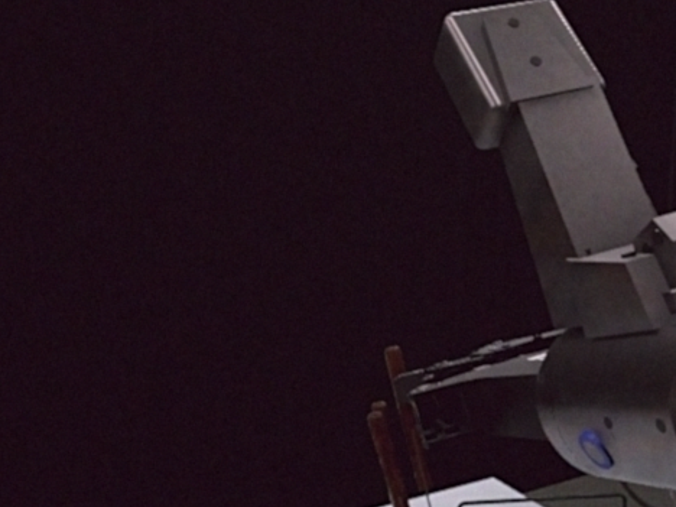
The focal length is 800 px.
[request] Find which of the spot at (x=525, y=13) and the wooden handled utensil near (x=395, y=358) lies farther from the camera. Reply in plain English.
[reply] Given the spot at (x=525, y=13) and the wooden handled utensil near (x=395, y=358), the farther one from the lens is the wooden handled utensil near (x=395, y=358).
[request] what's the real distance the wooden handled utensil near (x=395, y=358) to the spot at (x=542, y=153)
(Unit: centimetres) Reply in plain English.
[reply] The estimated distance from the spot at (x=542, y=153) to the wooden handled utensil near (x=395, y=358) is 27.5 cm.
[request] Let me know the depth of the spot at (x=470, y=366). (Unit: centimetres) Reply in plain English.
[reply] The spot at (x=470, y=366) sits 47.2 cm from the camera.
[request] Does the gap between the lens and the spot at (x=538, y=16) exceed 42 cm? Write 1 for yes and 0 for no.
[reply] 0
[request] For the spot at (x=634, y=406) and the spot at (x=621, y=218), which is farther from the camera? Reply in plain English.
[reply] From the camera's viewpoint, the farther of the spot at (x=634, y=406) and the spot at (x=621, y=218) is the spot at (x=621, y=218).
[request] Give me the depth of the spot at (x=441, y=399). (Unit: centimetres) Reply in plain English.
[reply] The camera sees the spot at (x=441, y=399) at a depth of 35.0 cm.
